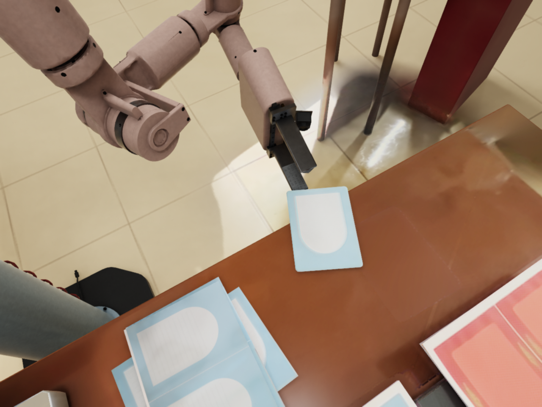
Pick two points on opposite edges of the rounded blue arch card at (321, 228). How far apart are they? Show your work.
Actual size ≈ 9.7 cm
Opposite edges: (291, 232), (354, 225)
Apparent size = √((354 - 291)² + (232 - 225)²) = 63 px
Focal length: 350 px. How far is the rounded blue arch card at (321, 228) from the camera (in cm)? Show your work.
Distance from the camera = focal length × actual size / apparent size = 350 × 9.7 / 63 = 53.9 cm
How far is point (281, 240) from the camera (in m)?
0.53
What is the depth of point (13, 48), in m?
0.34
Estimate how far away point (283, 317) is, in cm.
47.8
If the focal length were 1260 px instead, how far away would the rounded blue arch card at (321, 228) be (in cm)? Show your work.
Distance from the camera = focal length × actual size / apparent size = 1260 × 9.7 / 63 = 194.0 cm
